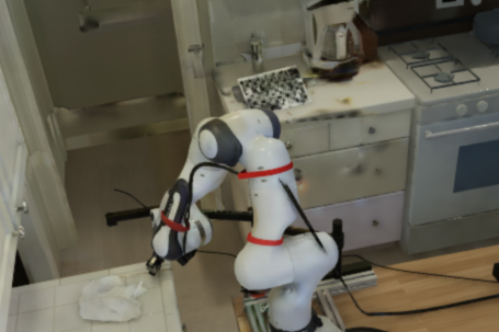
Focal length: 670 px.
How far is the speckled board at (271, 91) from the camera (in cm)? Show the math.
True size ≈ 28.2 cm
Opposite edges: (244, 98), (303, 83)
Size in the image = √((303 - 244)² + (98 - 83)²) = 61 px
Distance from the camera = focal length · true size / size in the image = 670 · 28.2 / 61 = 309.7 cm
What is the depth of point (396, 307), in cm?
198.7
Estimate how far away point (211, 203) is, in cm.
376.7
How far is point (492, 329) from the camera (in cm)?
188.7
